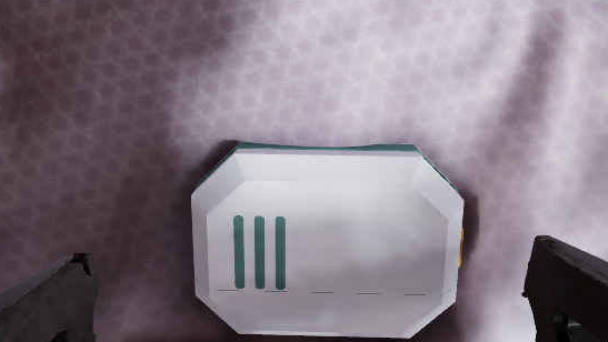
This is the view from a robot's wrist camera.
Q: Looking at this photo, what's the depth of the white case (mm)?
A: 96mm.
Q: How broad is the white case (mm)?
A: 59mm.
